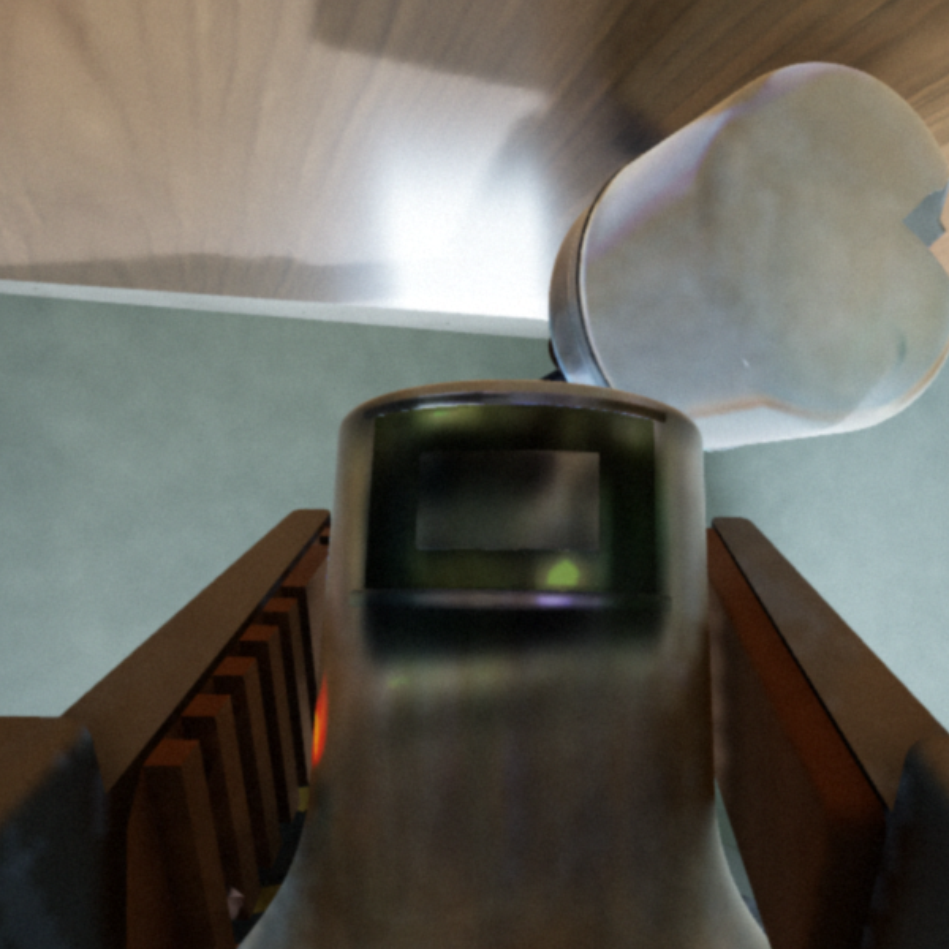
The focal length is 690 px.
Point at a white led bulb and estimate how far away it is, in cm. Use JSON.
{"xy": [832, 174], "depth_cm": 15.2}
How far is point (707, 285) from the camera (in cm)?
15.5
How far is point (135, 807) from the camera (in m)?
0.035
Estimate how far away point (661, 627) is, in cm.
4.8
